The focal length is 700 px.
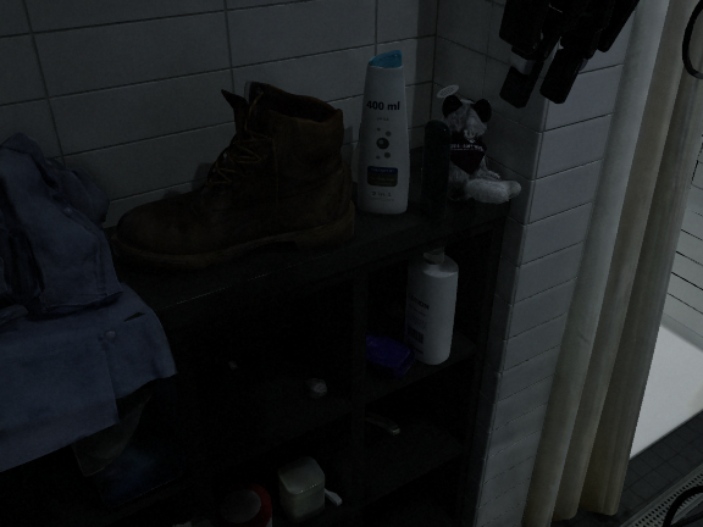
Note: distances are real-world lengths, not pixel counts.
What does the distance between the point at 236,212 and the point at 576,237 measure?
0.578 m

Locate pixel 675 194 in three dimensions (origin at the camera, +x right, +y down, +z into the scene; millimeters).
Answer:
(544, -116, 1142)

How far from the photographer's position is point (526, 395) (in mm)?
1286

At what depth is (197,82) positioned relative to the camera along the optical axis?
0.915 metres

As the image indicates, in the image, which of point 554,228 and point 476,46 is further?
point 554,228

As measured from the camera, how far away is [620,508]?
5.423ft

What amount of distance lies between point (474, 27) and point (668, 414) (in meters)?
1.370

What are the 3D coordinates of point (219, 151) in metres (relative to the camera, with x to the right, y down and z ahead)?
(-0.183, -0.155, 0.981)

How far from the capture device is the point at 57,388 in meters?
0.741

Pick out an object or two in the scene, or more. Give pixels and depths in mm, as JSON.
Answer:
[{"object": "shower curtain", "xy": [664, 116], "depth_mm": 1053}, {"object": "brown shoe", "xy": [264, 176], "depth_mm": 808}, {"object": "blue cloth", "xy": [64, 376], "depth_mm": 746}, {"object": "white bottle", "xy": [386, 166], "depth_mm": 936}, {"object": "dark bottle", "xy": [437, 178], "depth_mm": 926}]

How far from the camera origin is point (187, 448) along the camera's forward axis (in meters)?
0.932

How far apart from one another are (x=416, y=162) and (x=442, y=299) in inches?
8.92

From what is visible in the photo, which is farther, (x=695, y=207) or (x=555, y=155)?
(x=695, y=207)

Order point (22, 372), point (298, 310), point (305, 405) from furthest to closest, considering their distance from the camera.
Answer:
1. point (298, 310)
2. point (305, 405)
3. point (22, 372)

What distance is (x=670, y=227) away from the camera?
3.853 ft

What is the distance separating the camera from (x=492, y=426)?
4.184 ft

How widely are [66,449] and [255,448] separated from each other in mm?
264

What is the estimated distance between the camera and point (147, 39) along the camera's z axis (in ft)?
2.811
